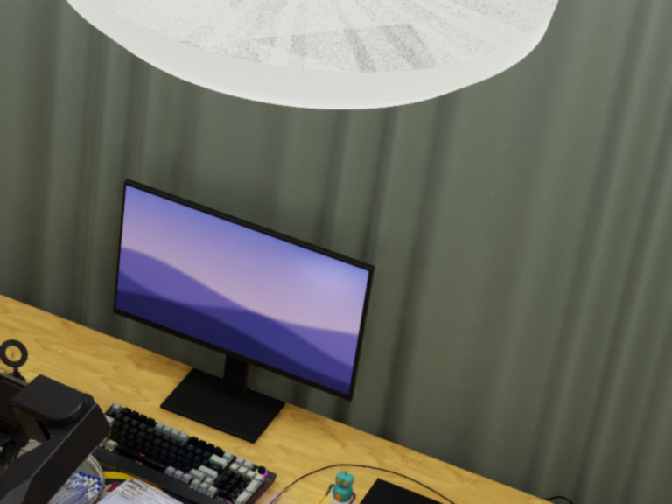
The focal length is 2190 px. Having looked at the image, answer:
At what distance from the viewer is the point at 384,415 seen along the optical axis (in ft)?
15.189

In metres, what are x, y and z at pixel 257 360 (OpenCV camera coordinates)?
(-0.161, 0.224, 4.485)

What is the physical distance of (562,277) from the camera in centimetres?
427.8

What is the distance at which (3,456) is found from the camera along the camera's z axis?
4.324m

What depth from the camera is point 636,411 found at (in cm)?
436.0

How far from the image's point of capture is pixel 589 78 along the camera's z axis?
13.187 feet

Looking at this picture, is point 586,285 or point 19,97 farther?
point 19,97

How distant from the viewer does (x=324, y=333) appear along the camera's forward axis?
437.9cm

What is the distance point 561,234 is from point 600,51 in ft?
1.332

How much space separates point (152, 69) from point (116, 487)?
2.754ft

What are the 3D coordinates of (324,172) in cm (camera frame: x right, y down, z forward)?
(-2.4, -15.9, 439.4)

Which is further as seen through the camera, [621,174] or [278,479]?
[278,479]

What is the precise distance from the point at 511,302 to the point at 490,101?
0.428 metres

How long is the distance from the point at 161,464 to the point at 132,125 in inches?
28.06

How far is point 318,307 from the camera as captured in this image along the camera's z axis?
14.284ft

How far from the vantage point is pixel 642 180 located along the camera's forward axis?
410.0cm
